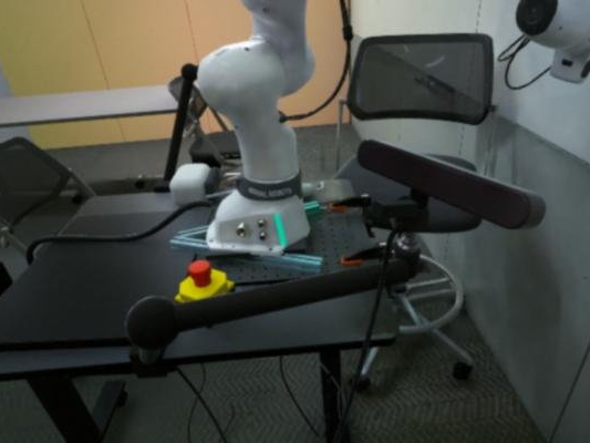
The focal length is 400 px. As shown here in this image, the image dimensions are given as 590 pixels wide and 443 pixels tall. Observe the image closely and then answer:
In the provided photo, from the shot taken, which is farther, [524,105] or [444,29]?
[444,29]

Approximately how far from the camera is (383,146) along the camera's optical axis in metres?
0.378

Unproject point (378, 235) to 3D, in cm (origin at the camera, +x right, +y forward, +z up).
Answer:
(50.5, 242.1, -8.4)

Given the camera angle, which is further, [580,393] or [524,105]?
[524,105]

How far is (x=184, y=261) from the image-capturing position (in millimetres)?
855

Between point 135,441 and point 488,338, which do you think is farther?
point 488,338

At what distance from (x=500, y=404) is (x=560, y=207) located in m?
0.762

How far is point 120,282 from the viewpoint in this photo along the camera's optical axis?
810 mm

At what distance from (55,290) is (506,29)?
4.802ft

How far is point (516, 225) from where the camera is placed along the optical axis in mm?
285

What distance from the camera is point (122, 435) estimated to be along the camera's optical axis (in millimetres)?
1462

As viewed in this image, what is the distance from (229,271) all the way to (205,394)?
96.3 cm

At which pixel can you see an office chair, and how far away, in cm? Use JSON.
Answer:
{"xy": [446, 67], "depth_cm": 138.1}

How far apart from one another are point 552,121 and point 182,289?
1.081m

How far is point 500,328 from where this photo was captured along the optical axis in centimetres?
151.6

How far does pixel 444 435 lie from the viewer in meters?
1.338

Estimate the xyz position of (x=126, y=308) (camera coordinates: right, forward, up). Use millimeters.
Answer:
(-303, 744, -157)

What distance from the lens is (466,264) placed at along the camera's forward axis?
1.769 metres
